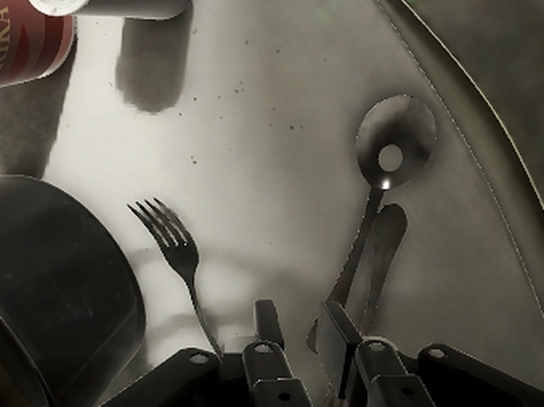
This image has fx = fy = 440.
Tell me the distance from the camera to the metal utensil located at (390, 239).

The estimated depth of the metal utensil located at (390, 239) from the camera is 23.8 cm.

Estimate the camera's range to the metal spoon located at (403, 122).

In camera coordinates, the metal spoon located at (403, 122) has a depth of 21.0 cm.

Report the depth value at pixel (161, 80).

From where the picture was taken, pixel (161, 80) is about 23.7 cm away.

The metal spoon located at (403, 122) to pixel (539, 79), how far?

The Euclidean distance from the metal spoon located at (403, 122) to pixel (539, 79) measures 10.0 cm.

